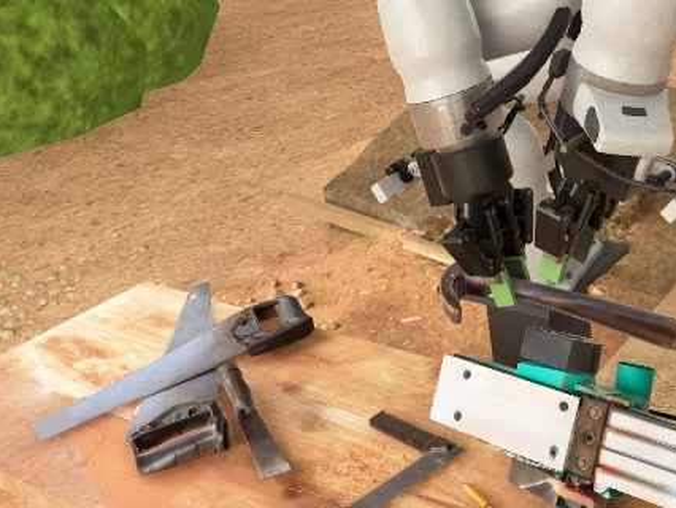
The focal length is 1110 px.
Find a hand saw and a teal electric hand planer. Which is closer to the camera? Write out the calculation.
Hand saw: at (189, 405), depth ≈ 145.3 cm
Teal electric hand planer: at (660, 448), depth ≈ 107.1 cm
Comparison: 107.1 < 145.3
Closer: teal electric hand planer
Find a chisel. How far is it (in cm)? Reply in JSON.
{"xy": [227, 380], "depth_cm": 148.9}
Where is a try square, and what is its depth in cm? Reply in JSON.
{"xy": [381, 494], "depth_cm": 123.7}
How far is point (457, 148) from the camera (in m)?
1.082
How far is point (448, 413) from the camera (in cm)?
122.7
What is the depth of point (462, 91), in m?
1.054
